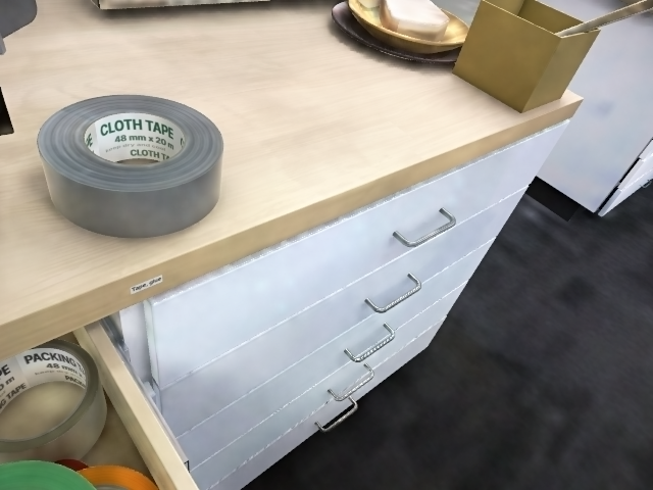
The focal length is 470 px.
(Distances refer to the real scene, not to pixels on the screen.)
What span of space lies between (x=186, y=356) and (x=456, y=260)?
1.990ft

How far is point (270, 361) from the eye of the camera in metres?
0.624

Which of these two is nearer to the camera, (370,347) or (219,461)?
(219,461)

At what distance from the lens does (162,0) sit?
0.637 metres

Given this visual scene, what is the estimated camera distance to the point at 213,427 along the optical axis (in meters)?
0.641

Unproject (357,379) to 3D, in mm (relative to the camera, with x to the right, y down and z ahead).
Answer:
(68, 292, 1015)

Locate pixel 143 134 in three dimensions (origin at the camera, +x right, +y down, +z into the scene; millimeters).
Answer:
(-162, -98, 412)

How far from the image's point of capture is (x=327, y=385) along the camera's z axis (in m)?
0.884

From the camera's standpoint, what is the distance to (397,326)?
94.5 cm

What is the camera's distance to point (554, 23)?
0.722 m

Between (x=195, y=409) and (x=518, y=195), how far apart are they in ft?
2.300

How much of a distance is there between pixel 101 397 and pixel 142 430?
8.0 cm

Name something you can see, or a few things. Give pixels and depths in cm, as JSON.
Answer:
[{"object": "large grey duct tape", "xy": [128, 200], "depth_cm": 33.2}, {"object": "utensil", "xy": [632, 9], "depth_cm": 61.2}, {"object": "open box", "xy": [517, 64], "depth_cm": 65.8}, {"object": "shallow dish", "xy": [419, 46], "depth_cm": 71.5}, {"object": "drawer", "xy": [353, 341], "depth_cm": 81.3}]

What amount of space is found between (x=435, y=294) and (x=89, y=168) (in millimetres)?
777

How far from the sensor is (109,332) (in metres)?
0.421

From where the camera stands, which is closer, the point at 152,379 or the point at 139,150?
the point at 139,150

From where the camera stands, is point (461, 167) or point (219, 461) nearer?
point (461, 167)

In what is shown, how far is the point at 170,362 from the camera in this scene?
45.6 centimetres
